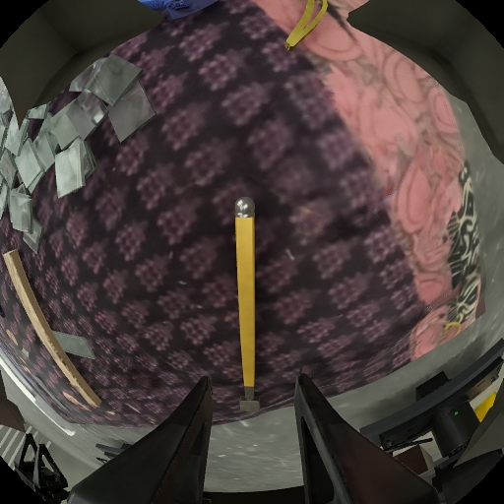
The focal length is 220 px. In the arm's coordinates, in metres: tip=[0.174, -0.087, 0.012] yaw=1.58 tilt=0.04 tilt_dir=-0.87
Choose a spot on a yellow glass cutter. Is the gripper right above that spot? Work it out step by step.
Yellow glass cutter: at (247, 216)
Going straight down, the gripper lands at: (257, 315)
Offset right in the image ≈ -0.004 m
Offset up in the image ≈ 0.065 m
Image right, in the arm's axes = (cos(yaw), sin(yaw)) = (cos(1.58), sin(1.58)) = (-0.009, 1.000)
Image up, in the arm's axes = (-sin(yaw), cos(yaw)) = (-1.000, -0.009)
Move = offset right * image right + offset up * image up = -0.004 * (-0.009, 1.000) + 0.065 * (-1.000, -0.009) = (-0.065, -0.005) m
Target = tip + move = (0.174, -0.087) + (-0.065, -0.005) = (0.109, -0.092) m
Distance to move = sqrt((-0.065)^2 + (-0.005)^2) = 0.065 m
Lined up (within 0.02 m)? 0.065 >= 0.02, so no
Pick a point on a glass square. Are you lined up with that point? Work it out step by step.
Glass square: at (66, 126)
Going straight down, the gripper lands at: (257, 315)
Offset right in the image ≈ -0.123 m
Offset up in the image ≈ 0.131 m
Image right, in the arm's axes = (cos(yaw), sin(yaw)) = (cos(1.58), sin(1.58)) = (-0.009, 1.000)
Image up, in the arm's axes = (-sin(yaw), cos(yaw)) = (-1.000, -0.009)
Move = offset right * image right + offset up * image up = -0.123 * (-0.009, 1.000) + 0.131 * (-1.000, -0.009) = (-0.130, -0.124) m
Target = tip + move = (0.174, -0.087) + (-0.130, -0.124) = (0.044, -0.211) m
Distance to move = sqrt((-0.130)^2 + (-0.124)^2) = 0.180 m
Lined up (within 0.02 m)? 0.180 >= 0.02, so no
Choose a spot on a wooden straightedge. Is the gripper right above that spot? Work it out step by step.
Wooden straightedge: at (32, 310)
Going straight down, the gripper lands at: (257, 315)
Offset right in the image ≈ -0.217 m
Offset up in the image ≈ -0.014 m, ignoring height (the point only appears above the landing spot because of the viewpoint)
Image right, in the arm's axes = (cos(yaw), sin(yaw)) = (cos(1.58), sin(1.58)) = (-0.009, 1.000)
Image up, in the arm's axes = (-sin(yaw), cos(yaw)) = (-1.000, -0.009)
Move = offset right * image right + offset up * image up = -0.217 * (-0.009, 1.000) + (-0.014) * (-1.000, -0.009) = (0.016, -0.217) m
Target = tip + move = (0.174, -0.087) + (0.016, -0.217) = (0.190, -0.304) m
Distance to move = sqrt(0.016^2 + (-0.217)^2) = 0.218 m
Lined up (within 0.02 m)? 0.218 >= 0.02, so no
